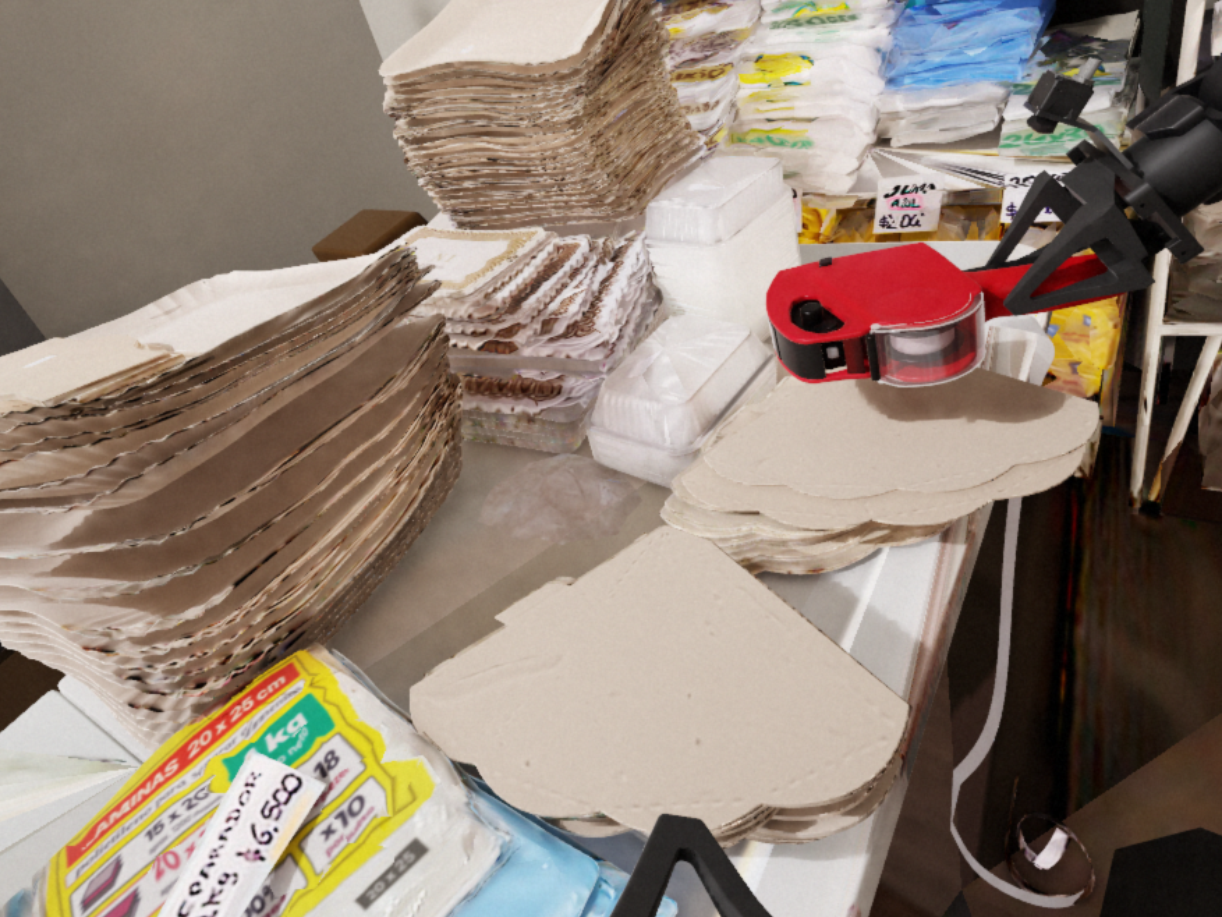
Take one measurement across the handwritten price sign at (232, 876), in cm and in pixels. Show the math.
Actual span: about 3.9 cm
Edges: (192, 853), (257, 890)
Span in the image = sqrt((257 - 192)^2 + (890 - 853)^2) = 75 px
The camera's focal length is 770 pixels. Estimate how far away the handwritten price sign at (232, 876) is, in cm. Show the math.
Depth = focal length * actual span / span in the image = 770 * 3.9 / 75 = 40.0 cm
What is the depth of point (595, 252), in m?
0.85
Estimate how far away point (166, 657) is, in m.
0.50
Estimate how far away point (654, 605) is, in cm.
49.8
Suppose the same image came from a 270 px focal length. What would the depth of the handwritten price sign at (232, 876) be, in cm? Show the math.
Depth = focal length * actual span / span in the image = 270 * 3.9 / 75 = 14.0 cm
